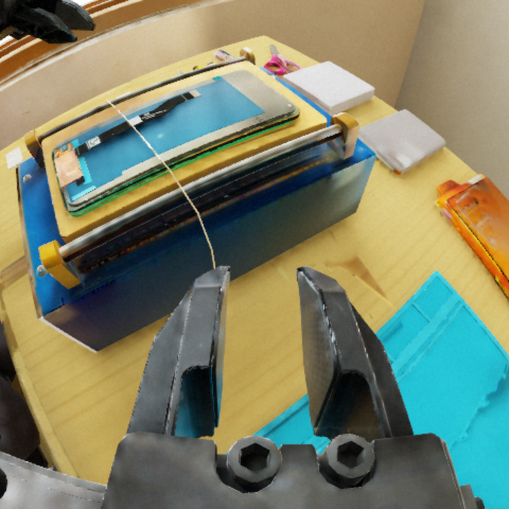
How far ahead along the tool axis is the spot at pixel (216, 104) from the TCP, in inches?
about 5.6 inches
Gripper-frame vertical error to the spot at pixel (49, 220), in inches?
down: 1.0 inches
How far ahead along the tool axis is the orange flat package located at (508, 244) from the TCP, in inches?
about 5.9 inches
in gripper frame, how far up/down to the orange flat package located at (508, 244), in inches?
down: 2.6 inches
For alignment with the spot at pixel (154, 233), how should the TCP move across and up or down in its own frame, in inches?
left: 2.5 inches and down: 1.1 inches
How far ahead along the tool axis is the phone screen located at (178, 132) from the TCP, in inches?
about 4.6 inches
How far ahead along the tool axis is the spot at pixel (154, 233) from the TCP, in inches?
about 3.2 inches
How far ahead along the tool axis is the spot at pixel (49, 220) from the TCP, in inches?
about 3.6 inches
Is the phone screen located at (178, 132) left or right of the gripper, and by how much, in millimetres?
left: 51 millimetres
